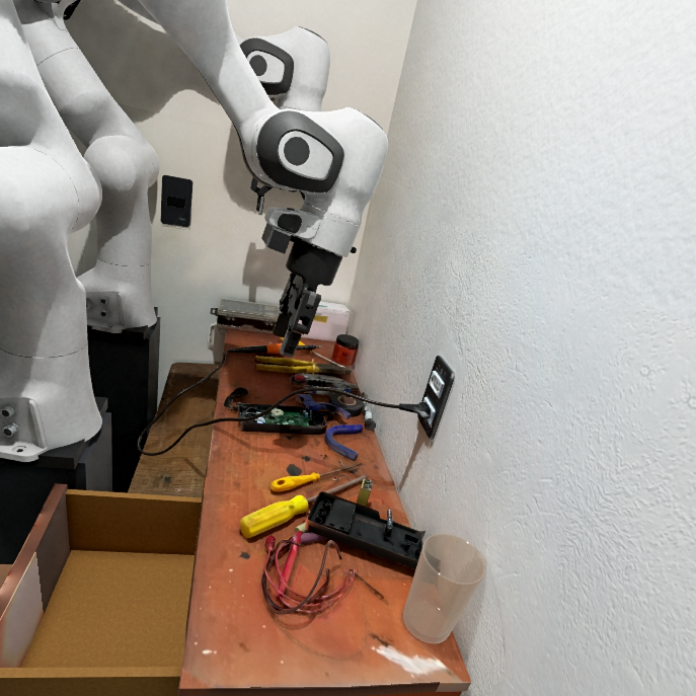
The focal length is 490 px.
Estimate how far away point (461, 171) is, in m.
0.713
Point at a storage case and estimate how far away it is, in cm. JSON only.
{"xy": [230, 319], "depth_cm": 122.0}
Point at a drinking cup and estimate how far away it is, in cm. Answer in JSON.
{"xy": [461, 574], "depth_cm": 56.4}
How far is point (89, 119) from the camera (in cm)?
92.8
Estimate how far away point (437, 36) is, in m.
0.886
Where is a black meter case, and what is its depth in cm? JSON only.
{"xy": [395, 548], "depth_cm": 65.5}
